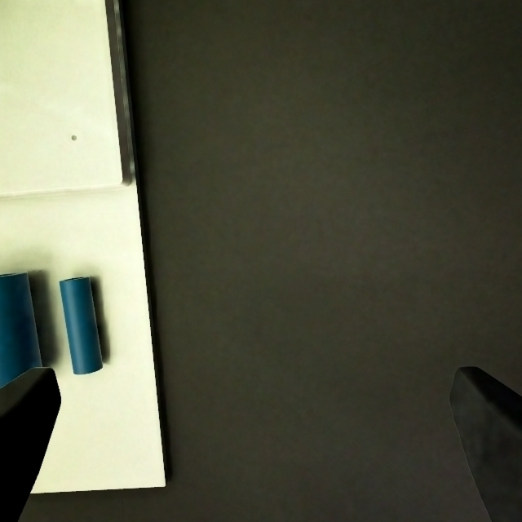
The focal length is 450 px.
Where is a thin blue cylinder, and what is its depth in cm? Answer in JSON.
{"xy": [87, 345], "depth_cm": 23.3}
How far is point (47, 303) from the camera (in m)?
0.246
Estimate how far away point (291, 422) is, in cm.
25.2
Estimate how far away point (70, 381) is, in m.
0.249
